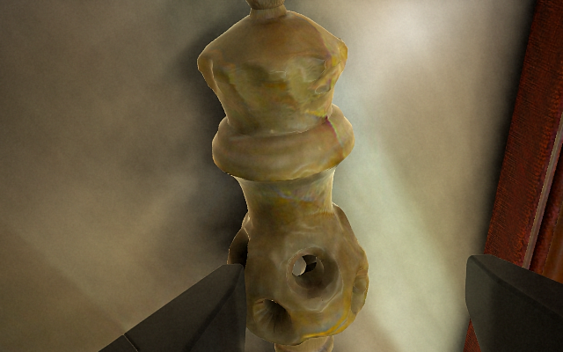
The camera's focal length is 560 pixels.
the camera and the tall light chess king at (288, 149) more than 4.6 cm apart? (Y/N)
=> Y
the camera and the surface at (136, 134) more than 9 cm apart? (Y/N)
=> Y
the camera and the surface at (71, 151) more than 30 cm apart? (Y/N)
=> N
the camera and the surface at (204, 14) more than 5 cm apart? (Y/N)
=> Y
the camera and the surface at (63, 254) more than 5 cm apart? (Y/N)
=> Y
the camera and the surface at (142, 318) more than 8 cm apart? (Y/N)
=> Y
